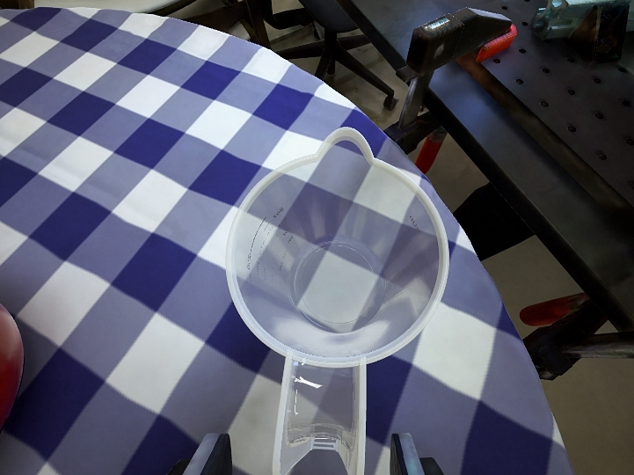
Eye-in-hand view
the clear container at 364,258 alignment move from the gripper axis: right 1.1 inches / up 1.7 inches
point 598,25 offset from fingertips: right 7.8 inches / up 8.2 inches / forward 4.8 inches
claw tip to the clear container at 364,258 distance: 4.2 inches
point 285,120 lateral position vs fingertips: left 1.5 inches
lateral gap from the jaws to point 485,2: right 6.0 inches
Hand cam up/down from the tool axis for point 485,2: up
